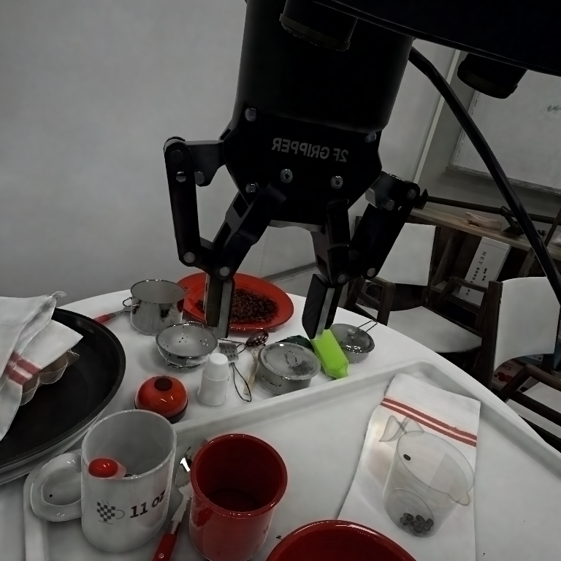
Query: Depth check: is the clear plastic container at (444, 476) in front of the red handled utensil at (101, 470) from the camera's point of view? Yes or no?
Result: No.
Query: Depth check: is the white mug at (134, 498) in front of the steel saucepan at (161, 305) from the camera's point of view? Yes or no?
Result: Yes.
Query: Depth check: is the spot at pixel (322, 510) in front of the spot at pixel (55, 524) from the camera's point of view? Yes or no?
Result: No.
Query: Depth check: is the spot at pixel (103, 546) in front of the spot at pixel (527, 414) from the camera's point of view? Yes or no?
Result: Yes.
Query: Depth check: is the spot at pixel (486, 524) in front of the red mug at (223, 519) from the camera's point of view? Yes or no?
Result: No.
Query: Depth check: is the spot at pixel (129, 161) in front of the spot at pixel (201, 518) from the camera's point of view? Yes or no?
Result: No.
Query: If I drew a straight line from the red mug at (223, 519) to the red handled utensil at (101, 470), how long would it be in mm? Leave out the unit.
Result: 146
